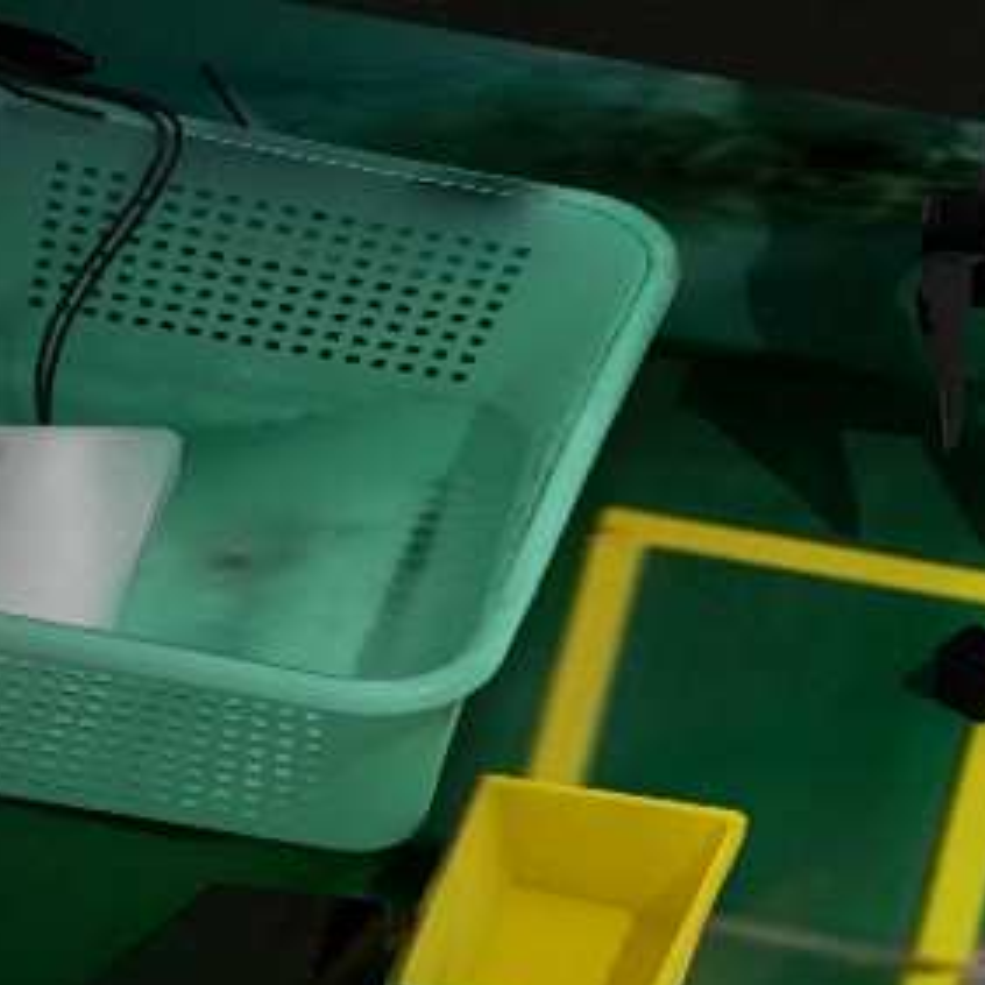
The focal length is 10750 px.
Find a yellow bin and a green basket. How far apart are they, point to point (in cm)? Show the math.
Yellow bin: at (585, 941), depth ≈ 411.6 cm
Green basket: at (378, 490), depth ≈ 434.3 cm
Gap in the image plane ≈ 20.3 cm
Depth gap = 434.3 - 411.6 = 22.7 cm
Total distance = sqrt(gap in the image plane^2 + depth gap^2) = sqrt(20.3^2 + 22.7^2) = 30.5 cm
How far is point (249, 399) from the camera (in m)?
4.386
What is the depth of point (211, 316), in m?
4.401
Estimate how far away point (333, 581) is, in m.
4.288
